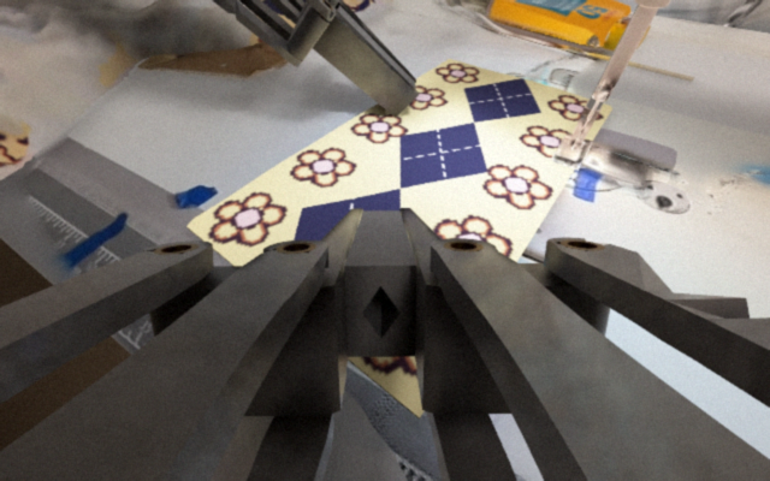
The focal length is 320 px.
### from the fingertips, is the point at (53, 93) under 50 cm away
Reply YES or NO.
YES

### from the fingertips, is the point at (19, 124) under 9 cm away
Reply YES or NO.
NO

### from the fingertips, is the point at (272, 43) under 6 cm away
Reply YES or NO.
NO

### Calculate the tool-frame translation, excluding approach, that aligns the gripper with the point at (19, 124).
19.5 cm left / 4.5 cm up

